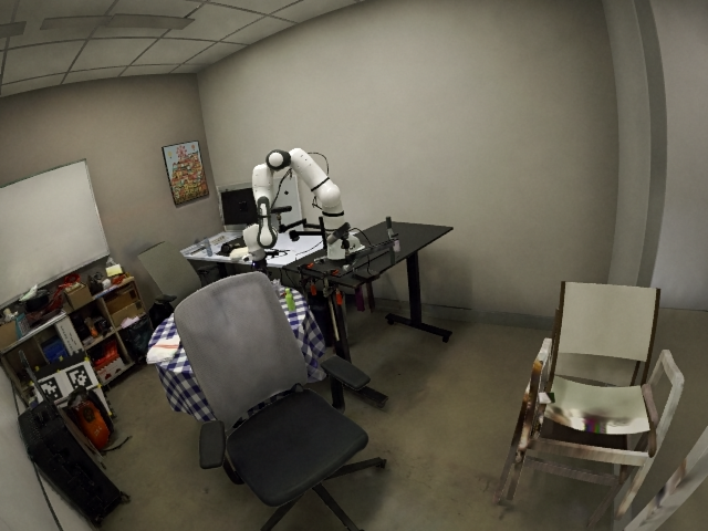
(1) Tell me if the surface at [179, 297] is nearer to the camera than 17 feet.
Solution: Yep.
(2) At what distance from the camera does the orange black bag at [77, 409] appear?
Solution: 4.9 feet.
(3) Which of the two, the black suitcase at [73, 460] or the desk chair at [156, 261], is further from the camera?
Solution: The desk chair.
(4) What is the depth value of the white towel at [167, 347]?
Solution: 4.7 feet.
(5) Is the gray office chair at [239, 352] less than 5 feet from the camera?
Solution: Yep.
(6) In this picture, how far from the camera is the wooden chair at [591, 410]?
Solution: 3.1 feet.
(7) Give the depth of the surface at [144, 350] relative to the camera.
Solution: 8.1 feet.
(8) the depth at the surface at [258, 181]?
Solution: 5.2 feet.
